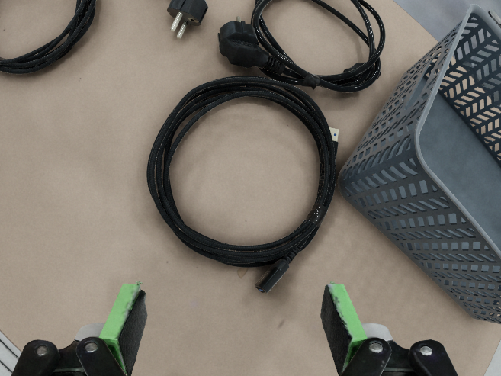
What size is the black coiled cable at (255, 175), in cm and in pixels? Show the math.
Physical span ~ 15.6 cm
Edges: (165, 120), (324, 217)
Span in the image = sqrt((324 - 165)**2 + (217 - 120)**2) = 186 px
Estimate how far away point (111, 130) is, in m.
0.26
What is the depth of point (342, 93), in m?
0.33
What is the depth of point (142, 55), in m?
0.29
